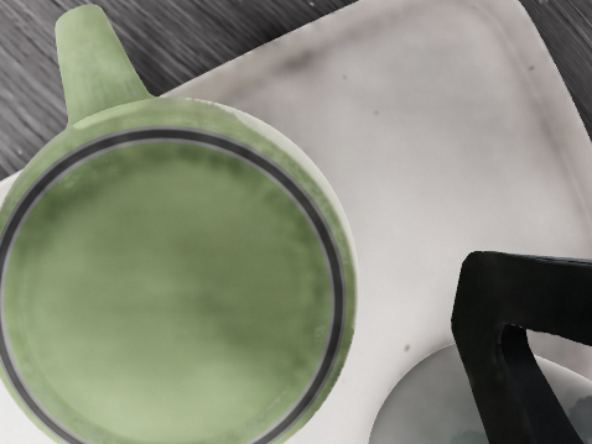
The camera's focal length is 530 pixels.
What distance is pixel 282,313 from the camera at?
8.0 centimeters
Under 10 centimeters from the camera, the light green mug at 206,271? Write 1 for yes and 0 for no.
1
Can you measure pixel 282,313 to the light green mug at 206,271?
1.3 centimeters
